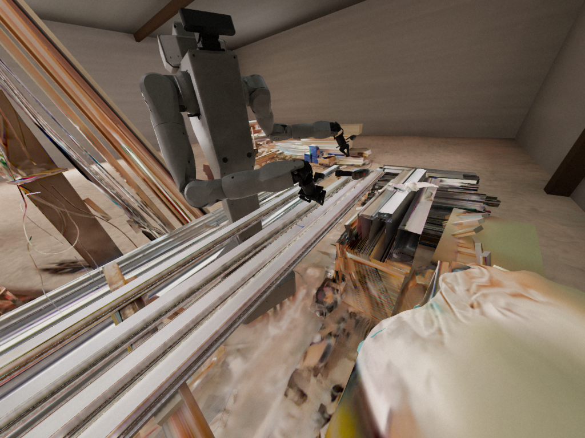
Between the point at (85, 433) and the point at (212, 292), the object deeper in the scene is the point at (212, 292).
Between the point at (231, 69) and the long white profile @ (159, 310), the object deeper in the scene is the point at (231, 69).
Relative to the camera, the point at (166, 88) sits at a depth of 0.715 m.
